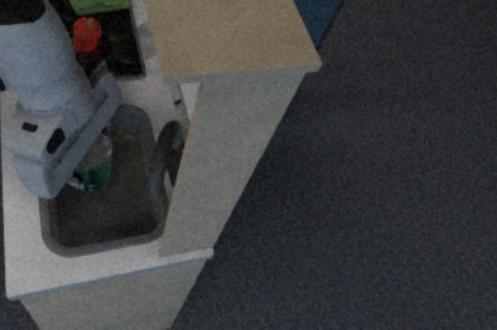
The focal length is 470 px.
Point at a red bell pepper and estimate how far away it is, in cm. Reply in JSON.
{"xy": [83, 38], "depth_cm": 79.7}
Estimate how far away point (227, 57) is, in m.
0.316
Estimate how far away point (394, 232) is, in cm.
150.2
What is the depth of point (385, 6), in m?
2.123
